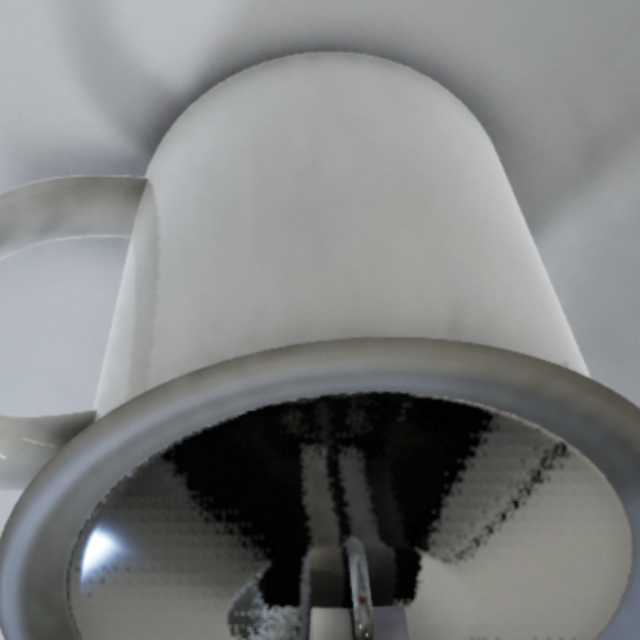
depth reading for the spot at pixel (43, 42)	7 inches
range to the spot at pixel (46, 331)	9 inches
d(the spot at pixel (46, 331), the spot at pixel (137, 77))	3 inches
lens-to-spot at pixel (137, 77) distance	7 inches
